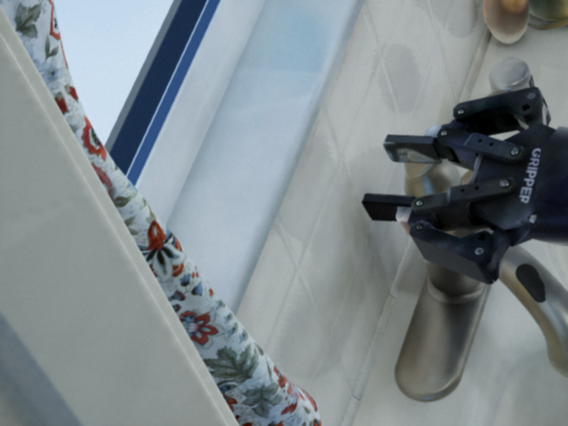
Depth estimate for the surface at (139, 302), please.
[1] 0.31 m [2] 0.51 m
[2] 0.51 m
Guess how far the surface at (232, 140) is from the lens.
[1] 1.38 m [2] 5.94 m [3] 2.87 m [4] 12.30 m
[1] 1.38 m
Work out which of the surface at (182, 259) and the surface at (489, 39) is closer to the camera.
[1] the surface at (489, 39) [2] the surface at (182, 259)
[2] the surface at (182, 259)
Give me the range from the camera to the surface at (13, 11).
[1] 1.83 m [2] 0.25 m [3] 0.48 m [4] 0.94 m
[4] 0.94 m
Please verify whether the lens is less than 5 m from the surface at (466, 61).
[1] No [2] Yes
[2] Yes
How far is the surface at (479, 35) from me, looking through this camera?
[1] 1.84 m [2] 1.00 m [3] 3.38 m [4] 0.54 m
[1] 1.84 m
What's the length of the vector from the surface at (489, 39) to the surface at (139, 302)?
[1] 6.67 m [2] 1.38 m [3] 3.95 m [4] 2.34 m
[2] 1.38 m
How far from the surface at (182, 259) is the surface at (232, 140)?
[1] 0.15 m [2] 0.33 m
[2] 0.33 m
